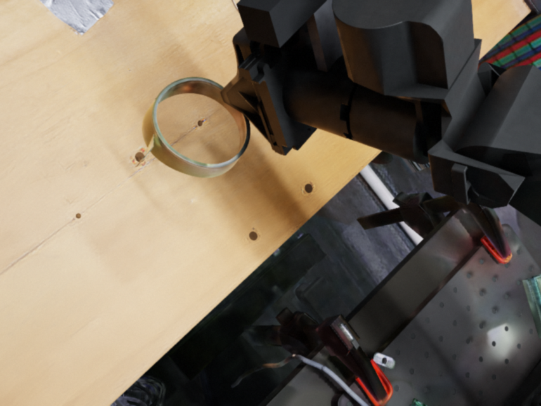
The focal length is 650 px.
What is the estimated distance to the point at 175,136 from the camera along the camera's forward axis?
2.038 feet

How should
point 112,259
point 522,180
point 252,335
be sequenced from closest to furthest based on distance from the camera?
point 522,180, point 112,259, point 252,335

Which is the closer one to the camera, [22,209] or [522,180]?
[522,180]

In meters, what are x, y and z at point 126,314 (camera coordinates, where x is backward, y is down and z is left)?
(-0.573, 0.098, 0.126)

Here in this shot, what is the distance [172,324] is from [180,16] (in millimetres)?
299

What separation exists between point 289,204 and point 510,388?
0.33 meters

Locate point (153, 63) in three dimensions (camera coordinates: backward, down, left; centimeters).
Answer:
(-62.5, -13.3, 11.2)

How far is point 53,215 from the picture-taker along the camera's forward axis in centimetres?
56.3

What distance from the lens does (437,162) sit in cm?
37.8

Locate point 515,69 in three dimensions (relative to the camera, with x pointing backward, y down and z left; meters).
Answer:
(-0.387, -0.079, -0.145)

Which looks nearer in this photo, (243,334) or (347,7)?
(347,7)

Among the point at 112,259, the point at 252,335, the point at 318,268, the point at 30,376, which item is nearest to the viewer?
the point at 30,376

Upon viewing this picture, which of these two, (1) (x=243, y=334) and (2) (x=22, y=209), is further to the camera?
(1) (x=243, y=334)

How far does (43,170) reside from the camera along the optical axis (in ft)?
1.86

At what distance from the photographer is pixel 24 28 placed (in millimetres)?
582

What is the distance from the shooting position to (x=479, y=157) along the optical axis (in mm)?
366

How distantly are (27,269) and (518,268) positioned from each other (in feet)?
1.78

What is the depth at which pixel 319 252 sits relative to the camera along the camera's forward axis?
152.7 cm

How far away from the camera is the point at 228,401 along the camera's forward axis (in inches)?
56.45

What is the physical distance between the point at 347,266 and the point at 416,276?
940 millimetres

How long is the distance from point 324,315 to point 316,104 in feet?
3.66

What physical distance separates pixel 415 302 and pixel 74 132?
0.40 m

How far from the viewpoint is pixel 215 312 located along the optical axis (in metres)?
1.42
